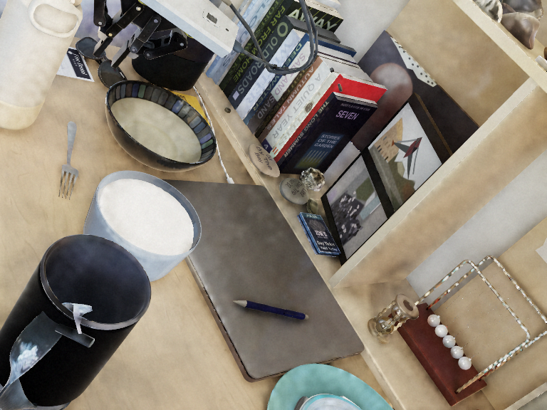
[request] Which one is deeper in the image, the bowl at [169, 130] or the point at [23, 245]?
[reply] the bowl at [169, 130]
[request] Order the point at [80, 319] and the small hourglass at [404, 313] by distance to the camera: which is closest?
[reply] the point at [80, 319]
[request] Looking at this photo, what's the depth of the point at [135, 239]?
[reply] 0.777 m
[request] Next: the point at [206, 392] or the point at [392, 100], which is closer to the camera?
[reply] the point at [206, 392]
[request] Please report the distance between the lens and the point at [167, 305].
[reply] 0.826 m
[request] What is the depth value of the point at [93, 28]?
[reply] 1.276 m
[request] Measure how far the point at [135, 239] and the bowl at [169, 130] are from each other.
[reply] 0.365 m
